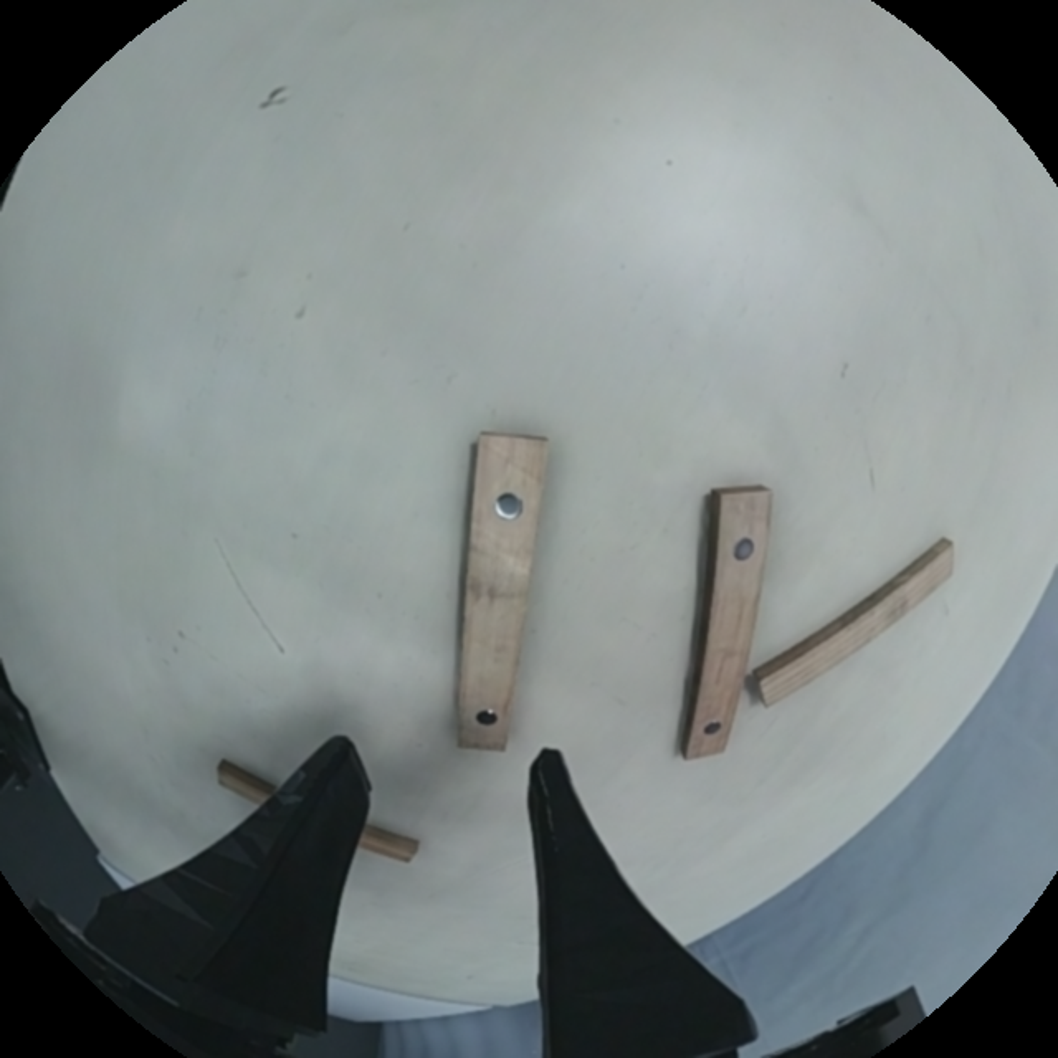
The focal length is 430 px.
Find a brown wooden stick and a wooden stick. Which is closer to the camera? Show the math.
Brown wooden stick: at (252, 792), depth ≈ 15.7 cm
Wooden stick: at (503, 607), depth ≈ 12.1 cm
Depths: 12.1 < 15.7
Closer to the camera: wooden stick
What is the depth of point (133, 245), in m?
0.082
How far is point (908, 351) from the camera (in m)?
0.102
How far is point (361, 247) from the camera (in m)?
0.093
